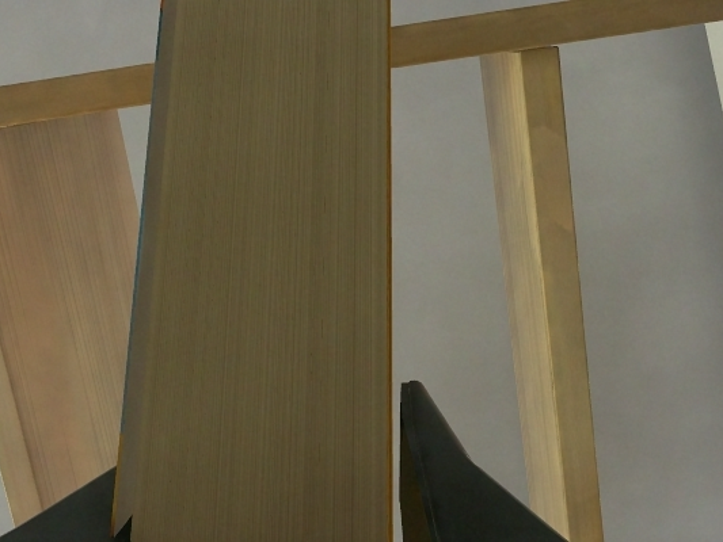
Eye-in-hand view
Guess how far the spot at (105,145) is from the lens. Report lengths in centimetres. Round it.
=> 49
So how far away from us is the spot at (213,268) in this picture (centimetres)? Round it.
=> 9
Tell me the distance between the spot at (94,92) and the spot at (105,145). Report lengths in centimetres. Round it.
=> 17
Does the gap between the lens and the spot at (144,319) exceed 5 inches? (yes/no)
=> No
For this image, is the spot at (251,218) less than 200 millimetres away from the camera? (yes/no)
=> Yes
